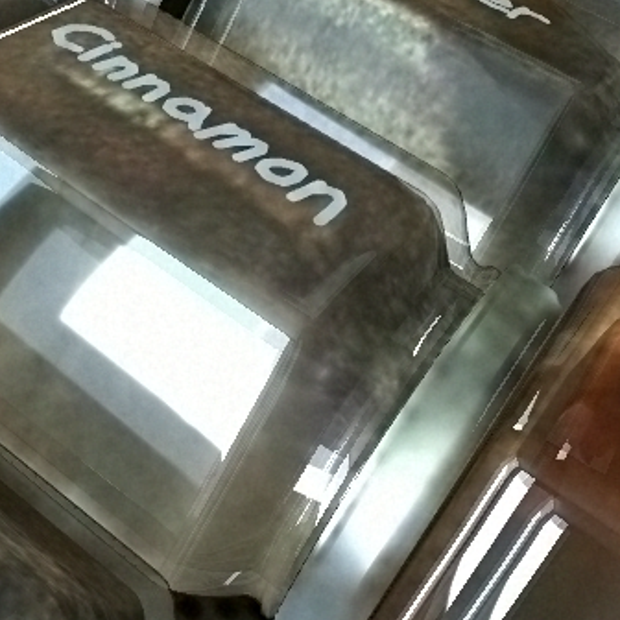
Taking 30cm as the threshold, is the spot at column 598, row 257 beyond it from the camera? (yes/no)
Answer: no
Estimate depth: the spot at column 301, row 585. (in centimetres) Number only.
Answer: 11.0
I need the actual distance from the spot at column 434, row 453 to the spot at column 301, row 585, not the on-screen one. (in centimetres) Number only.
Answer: 2.3
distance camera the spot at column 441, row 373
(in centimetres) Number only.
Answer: 10.8
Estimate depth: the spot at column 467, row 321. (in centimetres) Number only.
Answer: 11.1
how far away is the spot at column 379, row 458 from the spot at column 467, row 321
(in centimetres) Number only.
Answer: 2.0
